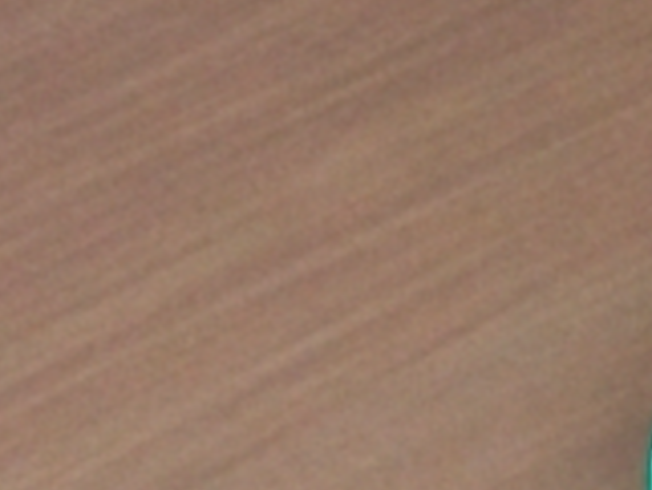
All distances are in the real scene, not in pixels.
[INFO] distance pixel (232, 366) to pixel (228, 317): 0.7 cm.
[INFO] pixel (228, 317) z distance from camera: 56.9 cm.
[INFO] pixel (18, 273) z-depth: 57.4 cm.
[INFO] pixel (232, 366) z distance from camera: 56.4 cm.
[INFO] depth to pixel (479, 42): 59.5 cm.
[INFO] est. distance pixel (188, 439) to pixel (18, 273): 2.9 cm.
